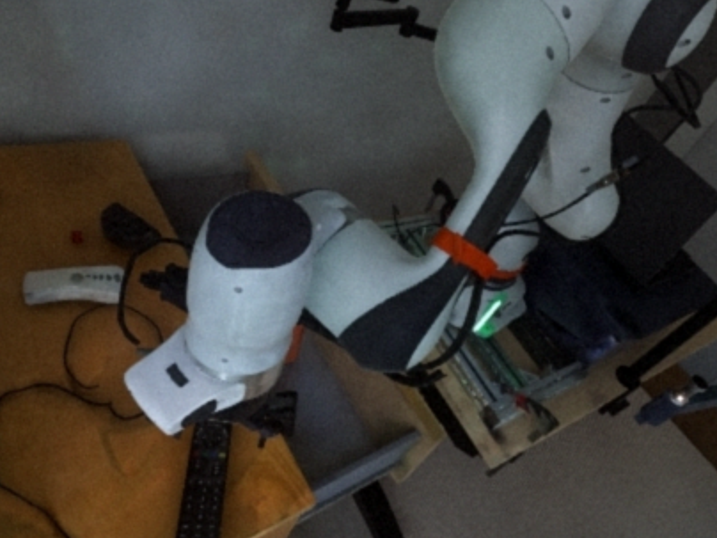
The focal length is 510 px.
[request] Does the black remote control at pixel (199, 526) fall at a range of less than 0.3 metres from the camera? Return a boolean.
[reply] False
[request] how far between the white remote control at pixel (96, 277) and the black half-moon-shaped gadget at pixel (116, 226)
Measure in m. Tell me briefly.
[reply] Roughly 0.108 metres in a straight line.
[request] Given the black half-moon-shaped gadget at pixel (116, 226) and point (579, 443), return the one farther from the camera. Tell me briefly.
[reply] Point (579, 443) is more distant.
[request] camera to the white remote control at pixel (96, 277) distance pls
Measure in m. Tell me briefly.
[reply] 0.806 metres, roughly.
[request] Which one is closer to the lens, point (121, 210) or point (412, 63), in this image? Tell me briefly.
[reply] The closer one is point (121, 210).
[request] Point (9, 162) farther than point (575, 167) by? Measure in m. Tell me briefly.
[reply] Point (9, 162) is farther by 0.253 metres.
